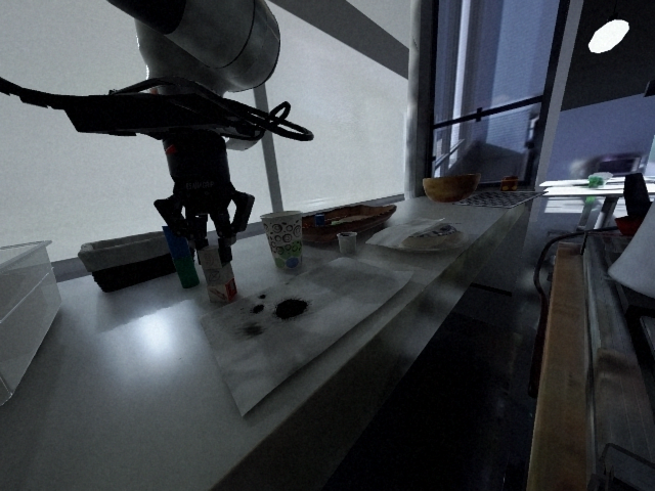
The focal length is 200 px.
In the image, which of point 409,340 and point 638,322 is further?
point 409,340

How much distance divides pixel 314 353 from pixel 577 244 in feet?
1.910

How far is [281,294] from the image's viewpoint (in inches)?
12.54

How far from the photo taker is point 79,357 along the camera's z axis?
0.226 metres

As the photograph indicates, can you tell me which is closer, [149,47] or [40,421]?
[40,421]

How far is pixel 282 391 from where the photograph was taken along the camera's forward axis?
0.166 meters

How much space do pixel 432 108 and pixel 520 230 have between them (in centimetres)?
109.1

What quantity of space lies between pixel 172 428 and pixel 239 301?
0.560 ft

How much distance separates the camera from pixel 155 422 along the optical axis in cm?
15.2

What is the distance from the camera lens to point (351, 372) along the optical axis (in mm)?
196

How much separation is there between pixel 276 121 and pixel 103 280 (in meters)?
0.460

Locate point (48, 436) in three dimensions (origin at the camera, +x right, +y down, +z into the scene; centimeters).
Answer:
(-21.1, 14.4, 15.0)

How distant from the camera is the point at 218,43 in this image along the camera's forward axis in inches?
7.82

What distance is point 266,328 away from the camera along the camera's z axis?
0.791 feet

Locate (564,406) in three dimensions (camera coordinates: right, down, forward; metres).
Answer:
(0.165, 0.112, 0.138)

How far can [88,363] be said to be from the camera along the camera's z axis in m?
0.216

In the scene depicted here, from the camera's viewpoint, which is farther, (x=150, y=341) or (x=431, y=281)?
(x=431, y=281)
